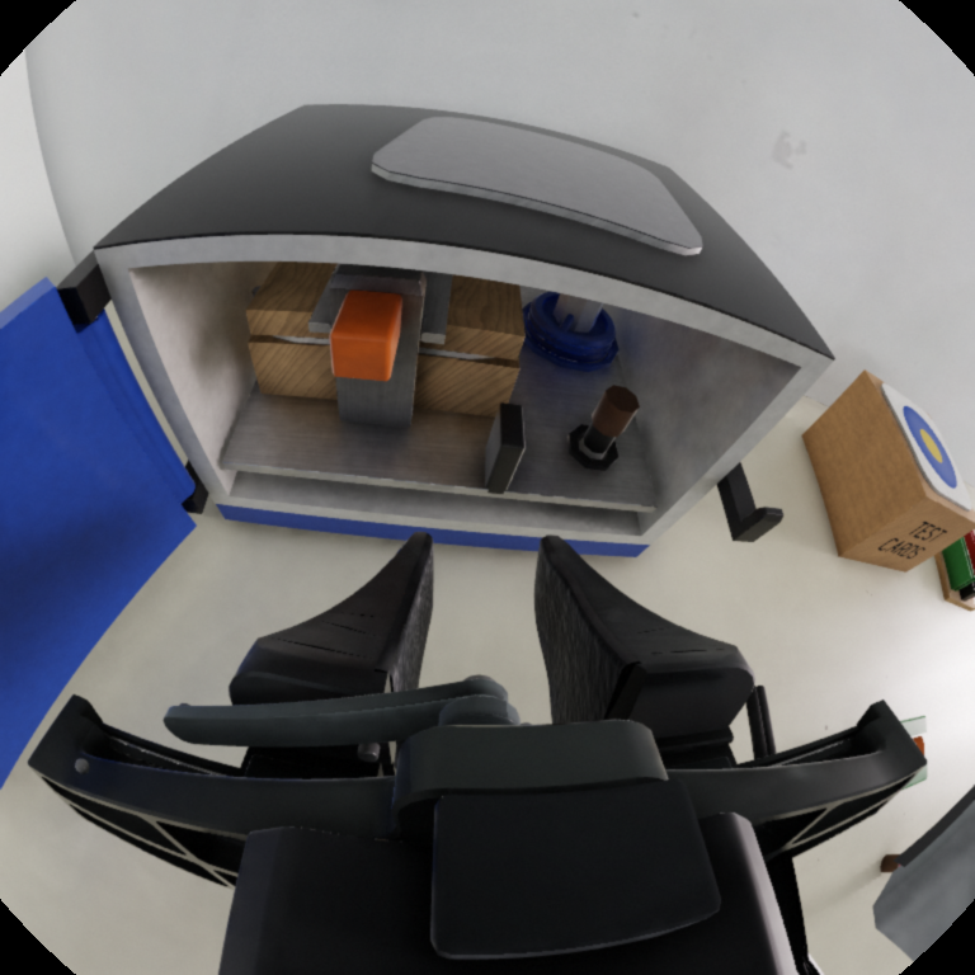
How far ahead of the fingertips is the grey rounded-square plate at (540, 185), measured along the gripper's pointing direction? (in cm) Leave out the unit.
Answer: 4.6
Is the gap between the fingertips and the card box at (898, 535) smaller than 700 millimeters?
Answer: yep
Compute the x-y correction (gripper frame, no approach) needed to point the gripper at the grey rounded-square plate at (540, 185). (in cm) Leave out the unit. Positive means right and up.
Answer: (+1.9, +11.2)
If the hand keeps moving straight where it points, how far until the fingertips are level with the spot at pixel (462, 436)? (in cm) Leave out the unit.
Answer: 9.4
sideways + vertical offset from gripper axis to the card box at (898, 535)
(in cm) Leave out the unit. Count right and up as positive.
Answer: (+35.4, -7.2)
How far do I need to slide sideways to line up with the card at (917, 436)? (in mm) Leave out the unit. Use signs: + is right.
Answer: +379
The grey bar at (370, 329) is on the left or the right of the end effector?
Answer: left
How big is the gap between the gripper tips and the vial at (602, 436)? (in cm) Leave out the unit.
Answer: 10.3
